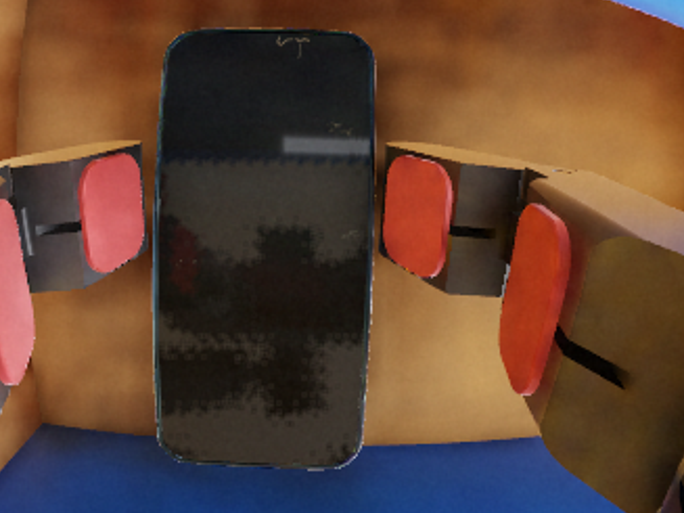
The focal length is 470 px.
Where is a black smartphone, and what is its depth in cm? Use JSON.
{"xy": [268, 283], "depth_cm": 16.5}
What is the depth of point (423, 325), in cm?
21.7
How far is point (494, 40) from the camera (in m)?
0.187
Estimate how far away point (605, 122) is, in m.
0.194
